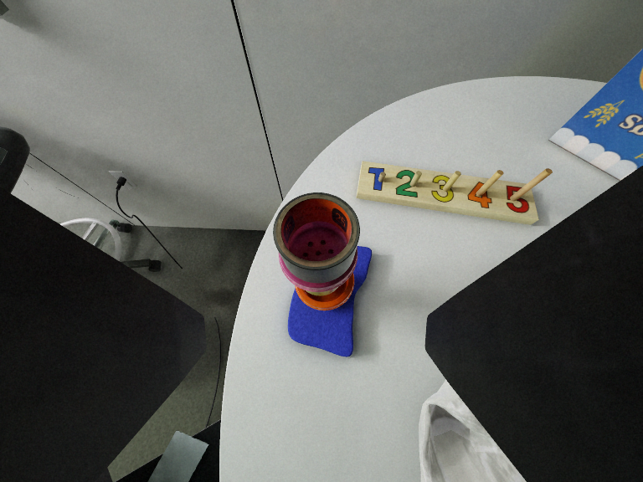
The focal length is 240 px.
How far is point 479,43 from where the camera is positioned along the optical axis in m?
0.56

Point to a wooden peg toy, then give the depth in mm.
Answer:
[455, 186], 303 mm

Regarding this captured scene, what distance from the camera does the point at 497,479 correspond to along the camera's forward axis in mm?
128

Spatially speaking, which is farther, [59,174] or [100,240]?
[100,240]

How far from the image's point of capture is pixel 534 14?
513 millimetres

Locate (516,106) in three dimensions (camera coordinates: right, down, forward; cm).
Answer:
(32.2, -22.1, 38.9)

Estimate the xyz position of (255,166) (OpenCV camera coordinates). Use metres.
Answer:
(-0.272, -0.307, 0.979)

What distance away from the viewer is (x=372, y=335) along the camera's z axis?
0.24m

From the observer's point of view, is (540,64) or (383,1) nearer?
(383,1)

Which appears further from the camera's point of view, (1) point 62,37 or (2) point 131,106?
(2) point 131,106

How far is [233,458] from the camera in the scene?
0.20 m

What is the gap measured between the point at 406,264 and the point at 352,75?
60.4 centimetres

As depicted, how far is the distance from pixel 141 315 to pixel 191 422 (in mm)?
1421

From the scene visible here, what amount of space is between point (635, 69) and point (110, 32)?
38.23 inches

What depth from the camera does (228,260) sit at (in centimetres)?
141.2

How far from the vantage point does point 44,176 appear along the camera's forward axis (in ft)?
3.62

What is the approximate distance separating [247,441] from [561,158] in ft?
1.71

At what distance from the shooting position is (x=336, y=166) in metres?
0.34
